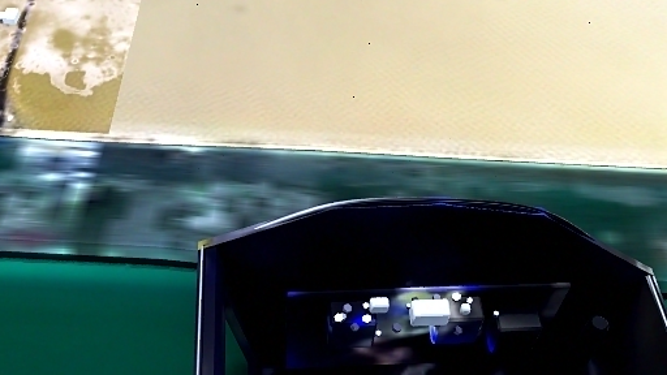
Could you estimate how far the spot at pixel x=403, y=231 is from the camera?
21.5 cm.

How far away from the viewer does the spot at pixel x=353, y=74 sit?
33.4 cm.

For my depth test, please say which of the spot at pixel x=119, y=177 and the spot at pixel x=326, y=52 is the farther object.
The spot at pixel x=326, y=52.

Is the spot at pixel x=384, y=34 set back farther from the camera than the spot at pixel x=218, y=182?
Yes.

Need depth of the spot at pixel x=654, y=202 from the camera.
30.2 cm.

